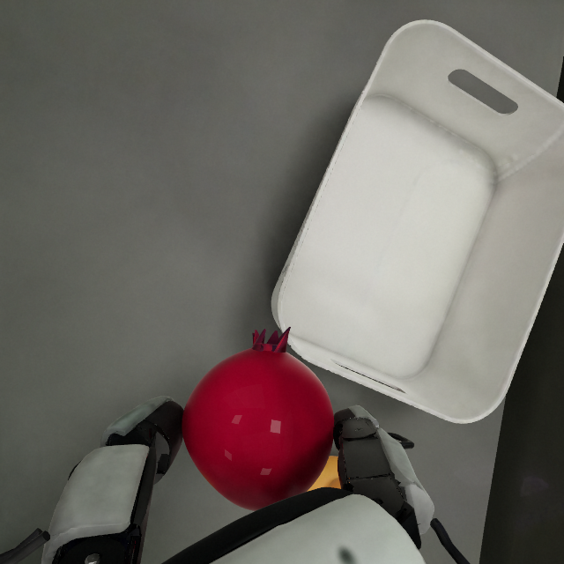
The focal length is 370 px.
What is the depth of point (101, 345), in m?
0.323
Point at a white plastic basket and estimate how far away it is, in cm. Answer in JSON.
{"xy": [453, 195], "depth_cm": 39.1}
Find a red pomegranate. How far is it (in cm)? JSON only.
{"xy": [241, 448], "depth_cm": 15.9}
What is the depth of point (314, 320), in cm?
36.0
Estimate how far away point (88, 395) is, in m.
0.321
